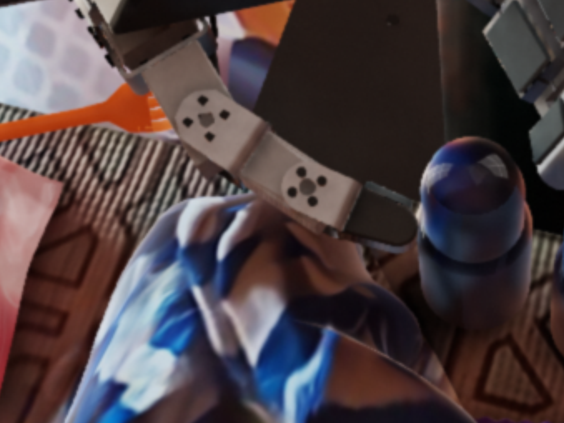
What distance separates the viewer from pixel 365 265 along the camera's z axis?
72.0 cm

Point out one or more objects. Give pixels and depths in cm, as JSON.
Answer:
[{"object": "long orange back scratcher", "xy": [130, 104], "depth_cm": 71.7}]

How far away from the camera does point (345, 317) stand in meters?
0.655

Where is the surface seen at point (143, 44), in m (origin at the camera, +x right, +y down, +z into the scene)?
(-0.052, -0.063, 0.636)

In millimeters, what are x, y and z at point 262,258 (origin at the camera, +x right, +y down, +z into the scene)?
(-8, 18, 663)

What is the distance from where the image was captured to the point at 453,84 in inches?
50.29

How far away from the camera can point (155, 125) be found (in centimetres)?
71.5

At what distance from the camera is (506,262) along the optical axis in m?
0.653

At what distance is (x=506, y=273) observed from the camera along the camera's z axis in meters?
0.658

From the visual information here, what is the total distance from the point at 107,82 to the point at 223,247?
2.317 ft

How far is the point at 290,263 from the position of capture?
66.2cm

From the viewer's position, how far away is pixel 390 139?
1586mm
